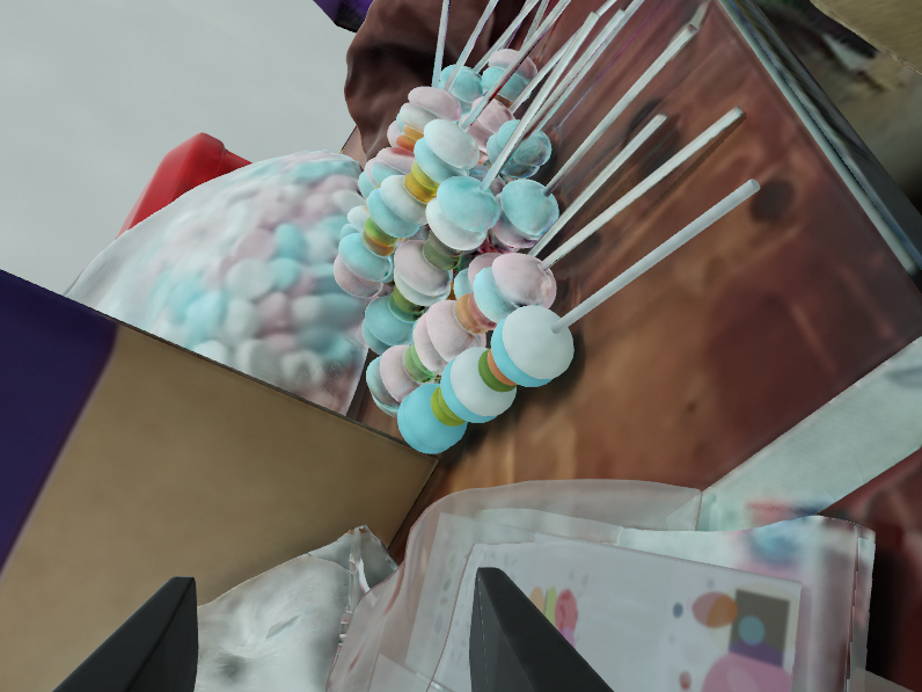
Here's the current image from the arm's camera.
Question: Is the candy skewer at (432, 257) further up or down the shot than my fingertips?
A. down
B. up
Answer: B

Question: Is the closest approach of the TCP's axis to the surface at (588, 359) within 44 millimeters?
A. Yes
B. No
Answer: B

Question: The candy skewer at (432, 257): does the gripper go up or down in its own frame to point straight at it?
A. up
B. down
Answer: B

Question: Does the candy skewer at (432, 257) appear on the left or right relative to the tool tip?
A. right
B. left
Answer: A

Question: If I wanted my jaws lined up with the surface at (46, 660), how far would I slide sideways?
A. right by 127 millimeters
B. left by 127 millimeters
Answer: B

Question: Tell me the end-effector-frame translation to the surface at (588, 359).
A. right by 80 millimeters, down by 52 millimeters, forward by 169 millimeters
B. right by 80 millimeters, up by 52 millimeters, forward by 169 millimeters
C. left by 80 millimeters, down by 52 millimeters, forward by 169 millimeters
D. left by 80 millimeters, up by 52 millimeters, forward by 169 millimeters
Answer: A

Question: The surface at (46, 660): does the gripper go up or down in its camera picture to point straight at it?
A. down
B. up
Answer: A

